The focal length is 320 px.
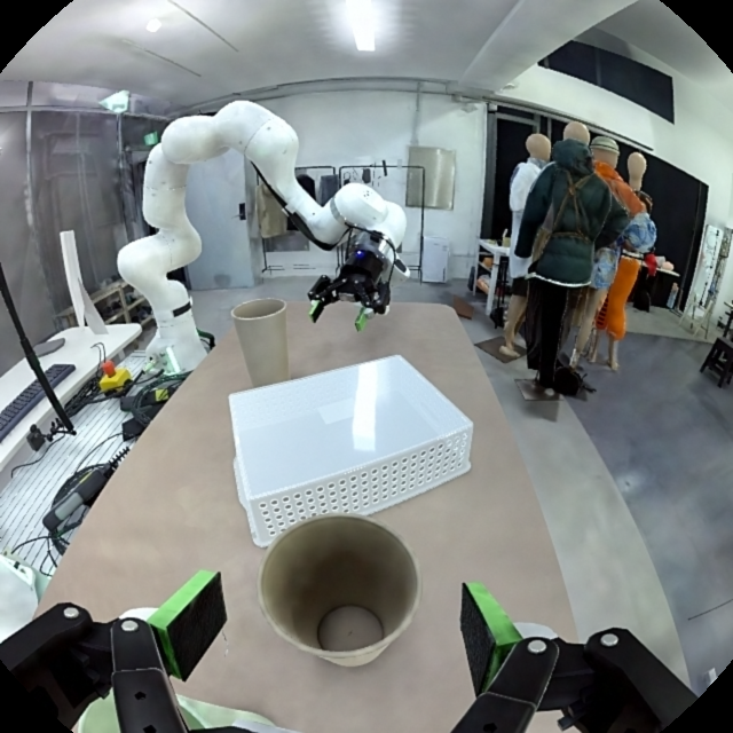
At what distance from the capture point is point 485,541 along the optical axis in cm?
30.8

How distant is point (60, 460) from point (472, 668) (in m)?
0.932

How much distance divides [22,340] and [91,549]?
0.452 m

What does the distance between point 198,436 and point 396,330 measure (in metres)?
0.505

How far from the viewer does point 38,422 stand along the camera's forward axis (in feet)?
1.797

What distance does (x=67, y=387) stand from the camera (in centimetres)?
68.3

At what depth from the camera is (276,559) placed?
0.526 feet

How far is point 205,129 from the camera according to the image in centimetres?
46.4

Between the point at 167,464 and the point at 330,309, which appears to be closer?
the point at 167,464

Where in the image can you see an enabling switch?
(68, 502)

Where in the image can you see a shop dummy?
(570, 230)

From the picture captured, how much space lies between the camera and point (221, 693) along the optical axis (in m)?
0.158

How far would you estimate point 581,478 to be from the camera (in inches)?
54.44

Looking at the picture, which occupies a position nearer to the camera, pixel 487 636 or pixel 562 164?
pixel 487 636

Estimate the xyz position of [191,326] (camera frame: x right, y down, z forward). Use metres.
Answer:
(-0.494, -0.112, 0.820)

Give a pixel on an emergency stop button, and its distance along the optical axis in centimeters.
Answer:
(121, 377), 75.5 centimeters

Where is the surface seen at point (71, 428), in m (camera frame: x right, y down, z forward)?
(-0.671, 0.142, 0.509)

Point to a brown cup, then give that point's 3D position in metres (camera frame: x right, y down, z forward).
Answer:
[336,614], at (-0.028, 0.231, 0.239)

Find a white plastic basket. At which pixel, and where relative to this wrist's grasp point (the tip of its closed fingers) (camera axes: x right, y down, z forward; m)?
(278, 424), offset (-0.094, -0.017, 0.270)

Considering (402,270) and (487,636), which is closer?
(487,636)

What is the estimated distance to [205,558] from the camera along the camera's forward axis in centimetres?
28.2

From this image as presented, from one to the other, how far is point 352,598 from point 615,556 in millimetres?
1483
